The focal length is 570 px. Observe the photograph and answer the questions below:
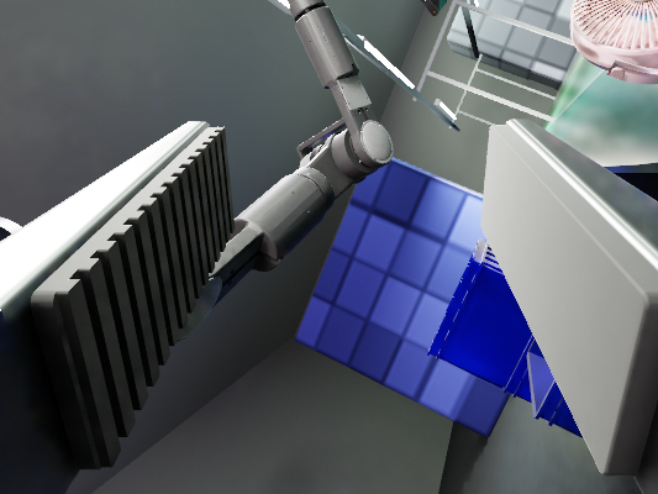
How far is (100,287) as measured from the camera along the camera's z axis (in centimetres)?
5.5

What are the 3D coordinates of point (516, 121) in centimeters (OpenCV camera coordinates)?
(3.3, -2.2, 10.0)

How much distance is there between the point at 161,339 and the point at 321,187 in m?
0.727

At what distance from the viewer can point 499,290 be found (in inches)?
77.76

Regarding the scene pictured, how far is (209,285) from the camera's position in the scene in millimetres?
633

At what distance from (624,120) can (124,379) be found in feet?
3.842

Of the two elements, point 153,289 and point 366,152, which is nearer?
point 153,289

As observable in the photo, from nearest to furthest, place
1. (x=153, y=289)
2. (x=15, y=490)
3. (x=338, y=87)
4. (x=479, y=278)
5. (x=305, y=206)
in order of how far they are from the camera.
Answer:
(x=15, y=490)
(x=153, y=289)
(x=305, y=206)
(x=338, y=87)
(x=479, y=278)

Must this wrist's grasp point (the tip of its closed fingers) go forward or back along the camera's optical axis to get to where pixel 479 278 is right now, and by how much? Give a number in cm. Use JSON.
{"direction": "forward", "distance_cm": 187.8}

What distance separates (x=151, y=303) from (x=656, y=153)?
772 mm

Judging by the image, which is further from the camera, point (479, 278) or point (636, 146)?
point (479, 278)

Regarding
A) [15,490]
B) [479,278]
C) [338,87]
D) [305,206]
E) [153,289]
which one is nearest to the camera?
[15,490]

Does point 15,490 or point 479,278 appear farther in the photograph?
point 479,278

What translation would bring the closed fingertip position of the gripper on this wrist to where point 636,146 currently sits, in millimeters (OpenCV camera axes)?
(452, -136, 725)

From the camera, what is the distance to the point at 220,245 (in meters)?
0.102

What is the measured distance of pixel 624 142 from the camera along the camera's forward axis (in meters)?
0.947

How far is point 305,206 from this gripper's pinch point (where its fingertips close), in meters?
0.647

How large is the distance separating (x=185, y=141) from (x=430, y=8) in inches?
28.16

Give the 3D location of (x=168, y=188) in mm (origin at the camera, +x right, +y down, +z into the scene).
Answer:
(-21, -8, 76)

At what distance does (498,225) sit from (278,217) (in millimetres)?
632

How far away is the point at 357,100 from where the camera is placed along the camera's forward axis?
2.761ft

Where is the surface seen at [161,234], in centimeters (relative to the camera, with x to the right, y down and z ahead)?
(-2.1, -0.2, 7.1)

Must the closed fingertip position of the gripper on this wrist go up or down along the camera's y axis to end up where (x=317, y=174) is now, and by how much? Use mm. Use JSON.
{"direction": "up", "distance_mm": 87}

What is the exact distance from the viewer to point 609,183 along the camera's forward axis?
0.068 m

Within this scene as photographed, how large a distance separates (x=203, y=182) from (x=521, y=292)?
51 millimetres

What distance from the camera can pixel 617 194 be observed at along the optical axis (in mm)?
65

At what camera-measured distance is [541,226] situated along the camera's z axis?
0.238 ft
